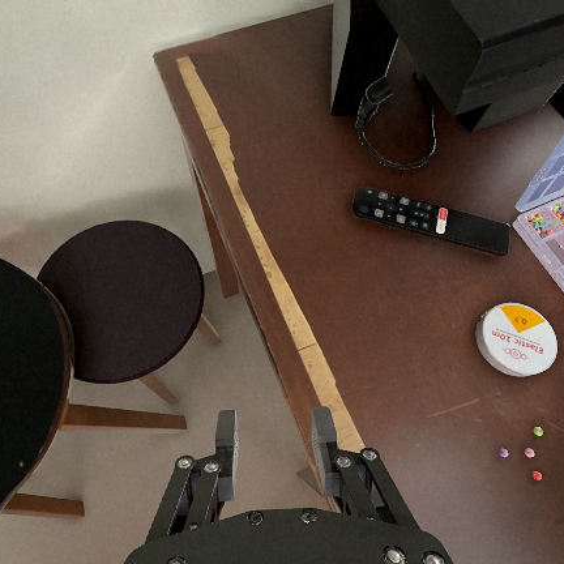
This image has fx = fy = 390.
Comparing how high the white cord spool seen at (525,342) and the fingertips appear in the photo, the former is higher.
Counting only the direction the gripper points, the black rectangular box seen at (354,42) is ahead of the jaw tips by 30.0 cm.
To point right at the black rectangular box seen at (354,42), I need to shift 9.2 cm to the right and 20.7 cm up.
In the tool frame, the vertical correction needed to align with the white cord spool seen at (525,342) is 5.5 cm down.
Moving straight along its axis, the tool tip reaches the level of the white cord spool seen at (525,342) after 17.0 cm.
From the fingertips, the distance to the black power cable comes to 35.9 cm.
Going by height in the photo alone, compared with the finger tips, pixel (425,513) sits lower.
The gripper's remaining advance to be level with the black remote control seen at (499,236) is 24.3 cm.
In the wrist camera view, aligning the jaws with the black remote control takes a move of 24.0 cm to the right and 2.6 cm up.
